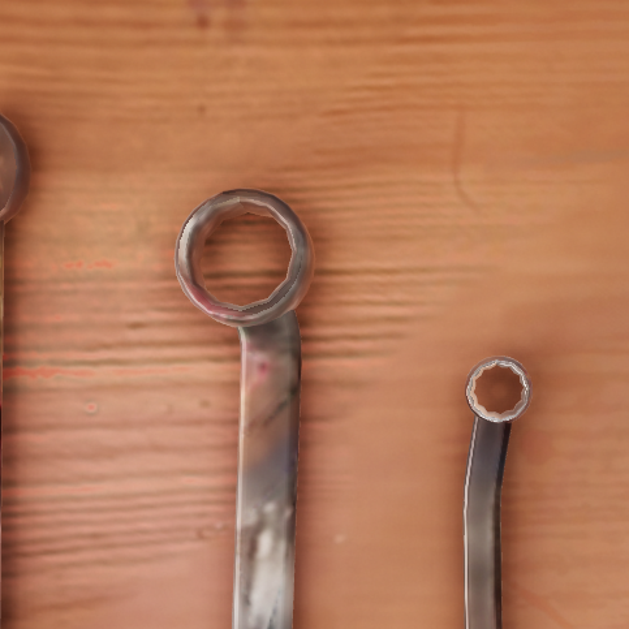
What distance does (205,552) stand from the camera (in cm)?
31.0

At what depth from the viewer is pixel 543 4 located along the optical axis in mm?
298

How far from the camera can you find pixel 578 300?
0.970 ft

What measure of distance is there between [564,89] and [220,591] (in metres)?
0.130

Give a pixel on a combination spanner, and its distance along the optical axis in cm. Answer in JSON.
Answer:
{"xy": [270, 438], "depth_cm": 30.1}

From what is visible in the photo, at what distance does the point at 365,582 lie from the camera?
303 millimetres

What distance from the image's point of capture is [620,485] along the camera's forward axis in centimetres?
29.4

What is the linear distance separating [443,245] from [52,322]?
3.45 inches

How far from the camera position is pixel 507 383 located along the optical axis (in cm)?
29.8

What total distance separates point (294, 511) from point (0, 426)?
0.222 ft

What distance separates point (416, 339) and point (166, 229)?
5.9 cm

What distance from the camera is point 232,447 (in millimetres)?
309

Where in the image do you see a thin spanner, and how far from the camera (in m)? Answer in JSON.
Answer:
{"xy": [479, 509], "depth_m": 0.294}

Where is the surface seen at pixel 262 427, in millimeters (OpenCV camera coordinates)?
(-11, 24, 301)

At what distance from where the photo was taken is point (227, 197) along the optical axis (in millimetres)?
300

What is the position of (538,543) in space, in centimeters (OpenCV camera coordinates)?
(4.7, 4.8, 29.7)
